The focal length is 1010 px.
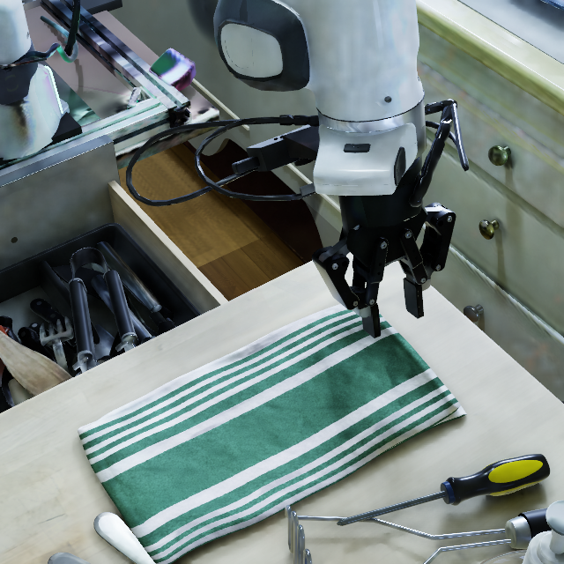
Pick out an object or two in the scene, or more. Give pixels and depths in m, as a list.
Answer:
- black handled masher [528, 529]: 0.818 m
- spoon [112, 536]: 0.846 m
- green striped towel [280, 397]: 0.946 m
- dark kitchen utensil [133, 283]: 1.276 m

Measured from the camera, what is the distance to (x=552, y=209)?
4.782ft

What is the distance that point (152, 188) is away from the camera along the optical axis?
8.590 feet

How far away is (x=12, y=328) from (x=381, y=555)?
0.634 metres

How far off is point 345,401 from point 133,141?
2.380ft

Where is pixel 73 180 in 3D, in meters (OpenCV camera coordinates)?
(-0.269, -0.132, 1.303)

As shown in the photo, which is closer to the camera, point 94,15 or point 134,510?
point 134,510

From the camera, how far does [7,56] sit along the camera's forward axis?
1.347m

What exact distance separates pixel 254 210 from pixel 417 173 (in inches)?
66.75

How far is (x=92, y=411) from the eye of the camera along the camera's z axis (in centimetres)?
94.5

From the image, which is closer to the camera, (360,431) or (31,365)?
(360,431)

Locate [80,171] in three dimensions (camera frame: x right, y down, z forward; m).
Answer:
(-0.260, -0.143, 1.302)

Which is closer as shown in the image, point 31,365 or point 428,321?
point 428,321

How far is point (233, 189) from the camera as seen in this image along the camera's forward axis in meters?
2.591

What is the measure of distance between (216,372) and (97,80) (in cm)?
83.0

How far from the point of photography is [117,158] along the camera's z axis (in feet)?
4.970

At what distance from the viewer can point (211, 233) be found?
2489 millimetres

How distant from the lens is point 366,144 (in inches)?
31.09
